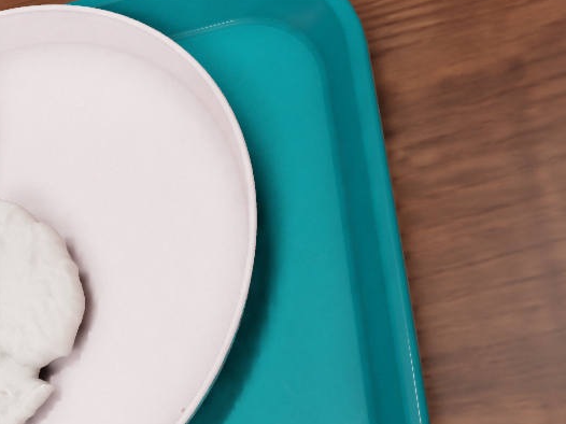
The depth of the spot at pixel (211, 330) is 23.1 cm.
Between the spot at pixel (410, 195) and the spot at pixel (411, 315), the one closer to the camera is the spot at pixel (411, 315).
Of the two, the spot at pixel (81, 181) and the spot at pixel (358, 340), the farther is the spot at pixel (81, 181).
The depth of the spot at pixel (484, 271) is 22.6 cm.
